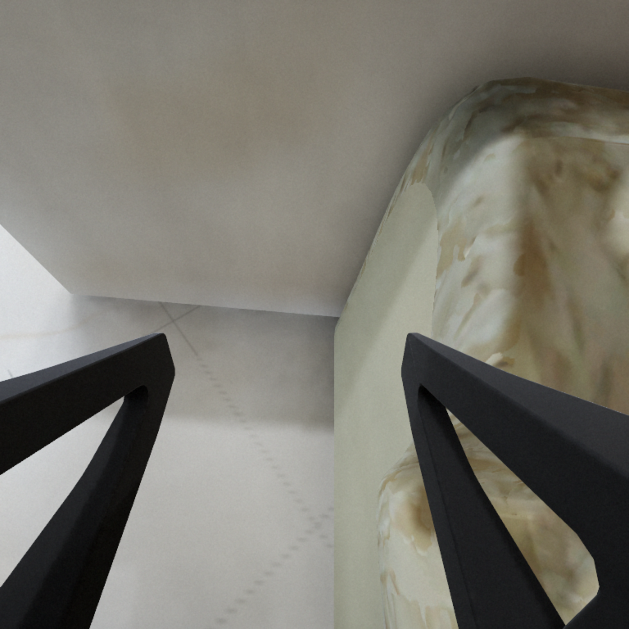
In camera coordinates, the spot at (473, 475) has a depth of 68 millimetres.
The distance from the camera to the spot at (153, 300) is 1035 millimetres.
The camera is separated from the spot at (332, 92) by 475 millimetres.
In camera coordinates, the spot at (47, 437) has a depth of 51 millimetres.
